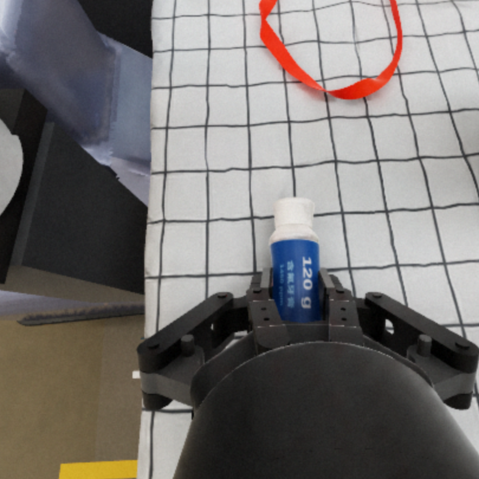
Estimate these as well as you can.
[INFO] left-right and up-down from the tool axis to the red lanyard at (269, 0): 2cm left, 25cm up
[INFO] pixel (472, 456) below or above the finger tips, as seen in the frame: below
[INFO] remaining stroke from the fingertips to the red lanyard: 18cm
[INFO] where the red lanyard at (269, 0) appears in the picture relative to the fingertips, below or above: above
